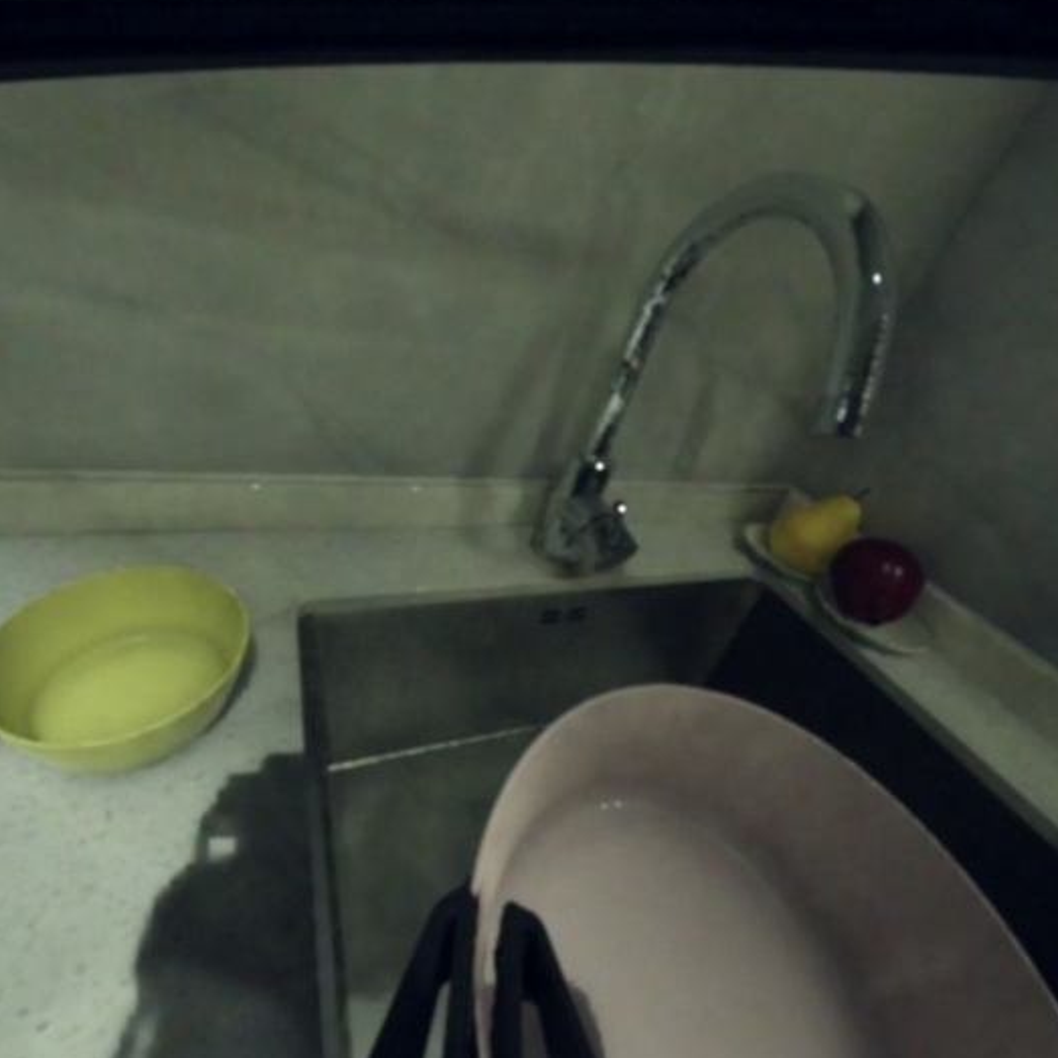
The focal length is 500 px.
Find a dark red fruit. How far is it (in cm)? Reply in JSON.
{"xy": [874, 573], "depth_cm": 47.8}
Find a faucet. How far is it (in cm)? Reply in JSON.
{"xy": [615, 541], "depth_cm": 40.0}
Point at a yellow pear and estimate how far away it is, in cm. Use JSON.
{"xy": [824, 535], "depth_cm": 53.7}
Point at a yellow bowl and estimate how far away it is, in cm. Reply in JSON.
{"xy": [142, 644], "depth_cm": 31.2}
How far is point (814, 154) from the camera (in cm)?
40.3
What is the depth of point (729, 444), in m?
0.573
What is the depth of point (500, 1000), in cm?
7.1
